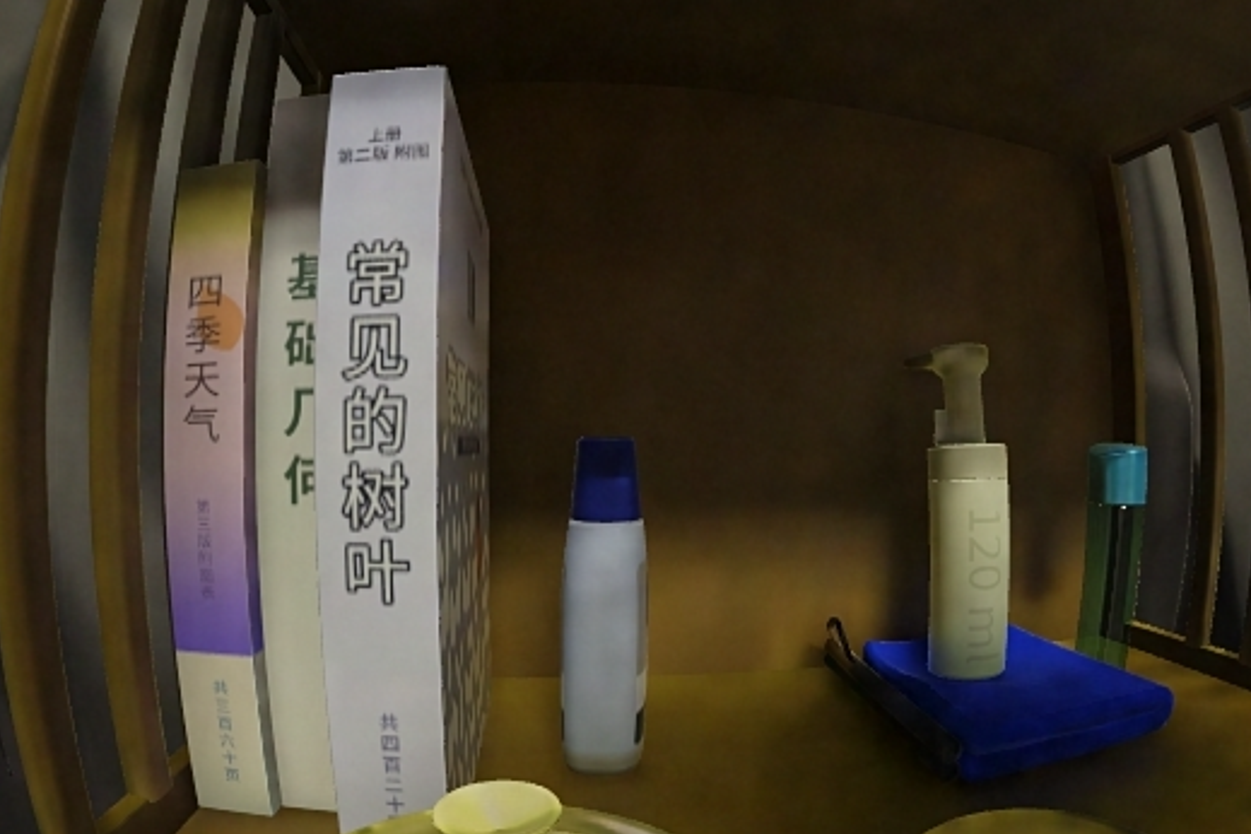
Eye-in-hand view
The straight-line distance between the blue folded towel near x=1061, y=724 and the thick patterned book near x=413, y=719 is 26 centimetres.
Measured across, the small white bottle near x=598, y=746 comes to 3 centimetres.
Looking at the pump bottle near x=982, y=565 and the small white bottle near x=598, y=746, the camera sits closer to the small white bottle.
